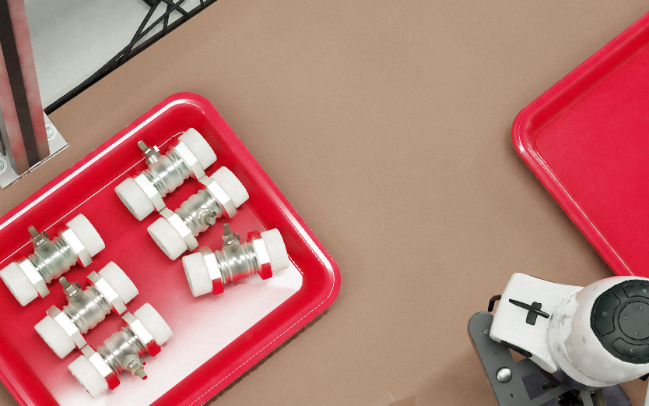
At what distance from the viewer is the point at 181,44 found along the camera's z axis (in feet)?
5.71

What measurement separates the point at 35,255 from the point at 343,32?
0.40 metres

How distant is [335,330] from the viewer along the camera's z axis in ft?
5.58

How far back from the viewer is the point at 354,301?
1.71 metres

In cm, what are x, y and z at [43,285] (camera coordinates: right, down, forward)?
(-27.4, 8.1, 163.3)

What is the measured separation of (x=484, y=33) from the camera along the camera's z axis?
1.78 meters

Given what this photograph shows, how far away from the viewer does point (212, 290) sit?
1660 mm

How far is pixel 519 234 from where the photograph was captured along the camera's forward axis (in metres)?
1.74

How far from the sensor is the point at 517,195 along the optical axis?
1751mm

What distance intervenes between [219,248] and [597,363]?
0.48 metres

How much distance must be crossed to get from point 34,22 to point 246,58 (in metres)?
0.22

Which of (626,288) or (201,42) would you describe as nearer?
(626,288)

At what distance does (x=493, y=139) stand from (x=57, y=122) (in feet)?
1.49

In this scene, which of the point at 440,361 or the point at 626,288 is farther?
the point at 440,361

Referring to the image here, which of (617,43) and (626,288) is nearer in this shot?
(626,288)

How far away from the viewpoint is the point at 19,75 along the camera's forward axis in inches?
54.29

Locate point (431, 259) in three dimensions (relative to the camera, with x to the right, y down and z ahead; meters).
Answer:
(0.110, 0.058, 1.726)
